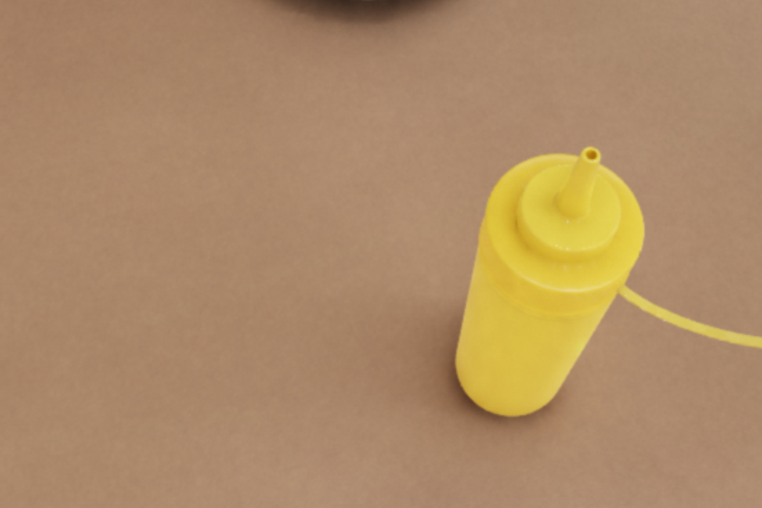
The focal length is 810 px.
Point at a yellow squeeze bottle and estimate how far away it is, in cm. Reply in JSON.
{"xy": [542, 352], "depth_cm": 35.3}
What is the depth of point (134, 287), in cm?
46.8
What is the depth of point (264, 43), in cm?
53.9
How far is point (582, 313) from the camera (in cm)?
31.6
